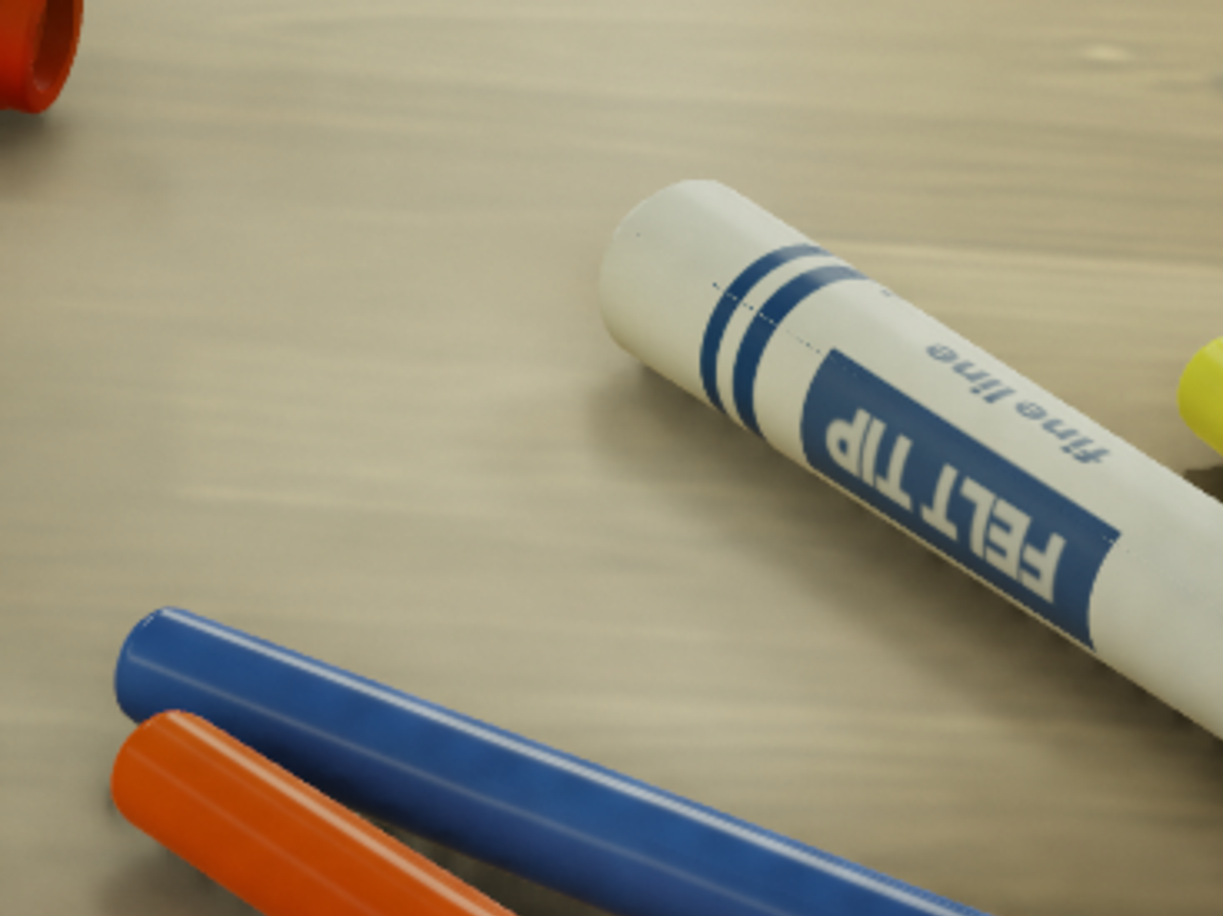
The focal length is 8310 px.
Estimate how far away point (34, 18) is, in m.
0.663
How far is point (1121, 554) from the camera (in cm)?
59.8
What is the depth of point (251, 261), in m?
0.653
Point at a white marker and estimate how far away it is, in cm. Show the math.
Position in the image: (1064, 477)
Opposite edges: (979, 579), (1084, 416)
Span in the image = √((1084 − 979)² + (579 − 416)²) = 194 px
Actual span ≈ 1.4 cm
Distance from the camera = focal length × actual span / span in the image = 8310 × 1.4 / 194 = 60.0 cm
